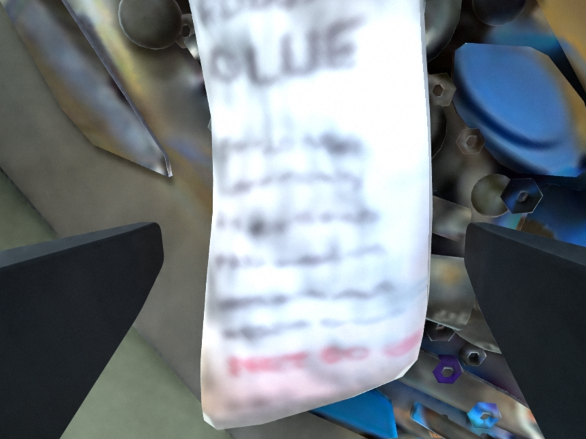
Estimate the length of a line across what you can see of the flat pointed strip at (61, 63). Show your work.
Actual size ≈ 1.8 cm
Opposite edges: (43, 75), (94, 42)
Size in pixels = √((94 - 43)² + (75 - 42)²) = 61 px
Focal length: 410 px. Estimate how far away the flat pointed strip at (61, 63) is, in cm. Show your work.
Distance from the camera = focal length × actual size / size in pixels = 410 × 1.8 / 61 = 12.1 cm
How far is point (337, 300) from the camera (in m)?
0.091
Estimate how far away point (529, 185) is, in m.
0.122
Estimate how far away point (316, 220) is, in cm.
8.8
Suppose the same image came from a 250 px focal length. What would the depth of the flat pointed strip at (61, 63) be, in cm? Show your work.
Distance from the camera = focal length × actual size / size in pixels = 250 × 1.8 / 61 = 7.4 cm
